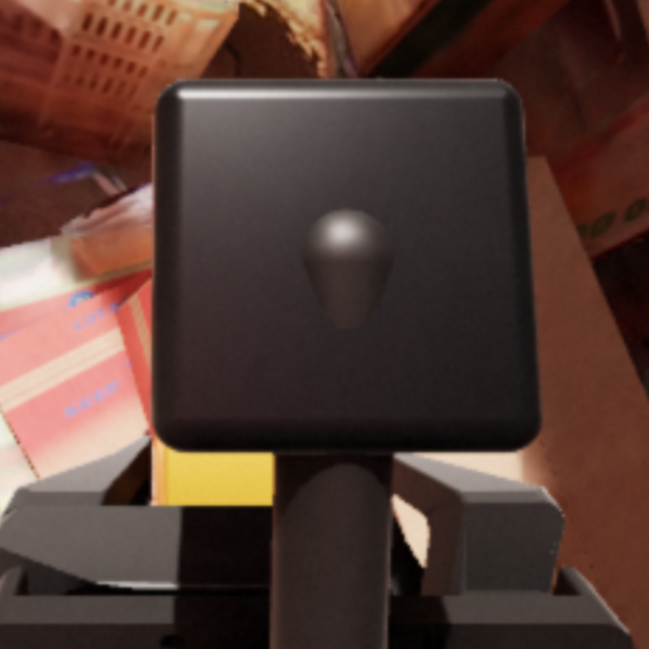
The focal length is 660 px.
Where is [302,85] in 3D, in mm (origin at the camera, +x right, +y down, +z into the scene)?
(-3, -26, 73)

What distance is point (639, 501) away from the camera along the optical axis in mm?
490

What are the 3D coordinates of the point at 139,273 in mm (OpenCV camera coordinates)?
(-184, -50, 622)

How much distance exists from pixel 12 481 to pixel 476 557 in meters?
0.462

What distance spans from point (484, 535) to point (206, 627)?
6.2cm

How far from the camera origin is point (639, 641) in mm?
445

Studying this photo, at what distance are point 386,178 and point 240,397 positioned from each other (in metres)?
0.028

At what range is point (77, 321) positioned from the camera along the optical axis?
553mm

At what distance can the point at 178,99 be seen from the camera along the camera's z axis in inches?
2.73

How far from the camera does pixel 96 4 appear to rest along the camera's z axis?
625mm

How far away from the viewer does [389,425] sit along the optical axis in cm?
6.9

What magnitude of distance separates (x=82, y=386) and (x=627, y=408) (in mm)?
420

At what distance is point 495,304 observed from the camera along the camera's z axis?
73 mm

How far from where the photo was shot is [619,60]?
1.583 meters

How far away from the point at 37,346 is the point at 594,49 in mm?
1533

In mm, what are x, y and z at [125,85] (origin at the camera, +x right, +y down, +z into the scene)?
(-235, -280, 736)

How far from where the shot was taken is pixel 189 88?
7.0 cm

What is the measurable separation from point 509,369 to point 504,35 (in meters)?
1.343
